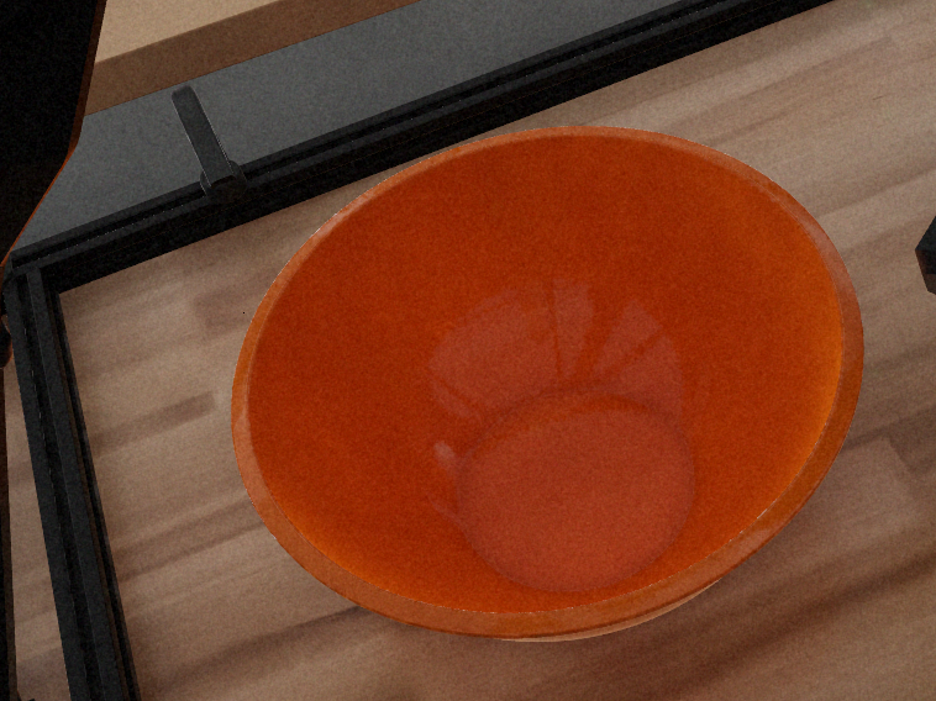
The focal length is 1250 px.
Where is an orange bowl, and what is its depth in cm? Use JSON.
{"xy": [564, 336], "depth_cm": 53.4}
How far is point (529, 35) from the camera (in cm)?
206.0
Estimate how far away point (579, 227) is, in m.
0.514
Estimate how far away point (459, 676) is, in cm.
47.5
